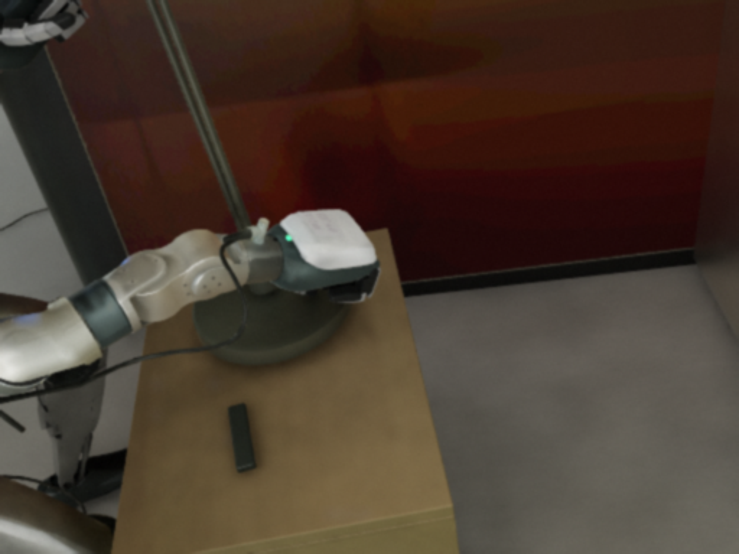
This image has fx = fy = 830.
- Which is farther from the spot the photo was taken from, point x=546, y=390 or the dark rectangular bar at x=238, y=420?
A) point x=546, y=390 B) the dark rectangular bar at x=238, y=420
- A
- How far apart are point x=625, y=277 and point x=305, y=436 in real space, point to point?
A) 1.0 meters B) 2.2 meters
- A
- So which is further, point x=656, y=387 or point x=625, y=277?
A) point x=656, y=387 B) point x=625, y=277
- B
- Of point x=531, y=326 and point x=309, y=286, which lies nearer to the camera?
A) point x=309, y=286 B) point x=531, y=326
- A
